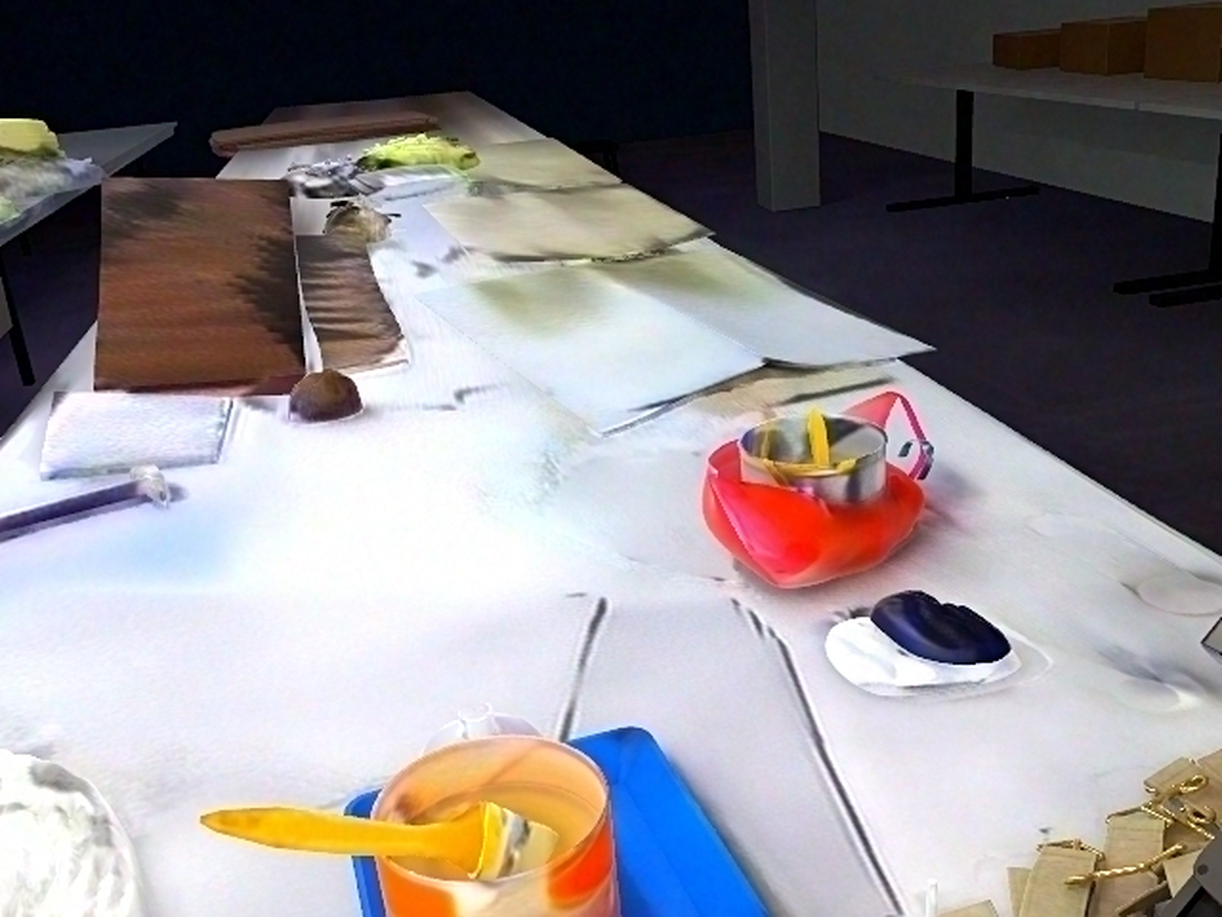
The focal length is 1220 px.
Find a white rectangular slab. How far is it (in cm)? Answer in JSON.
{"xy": [136, 428], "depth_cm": 168.2}
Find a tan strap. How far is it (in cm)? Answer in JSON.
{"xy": [1131, 849], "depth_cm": 75.9}
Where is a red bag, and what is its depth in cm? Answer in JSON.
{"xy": [808, 537], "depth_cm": 109.3}
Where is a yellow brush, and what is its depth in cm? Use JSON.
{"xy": [474, 839], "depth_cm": 63.5}
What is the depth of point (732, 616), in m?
1.100
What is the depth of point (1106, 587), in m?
1.089
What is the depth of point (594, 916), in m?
0.646
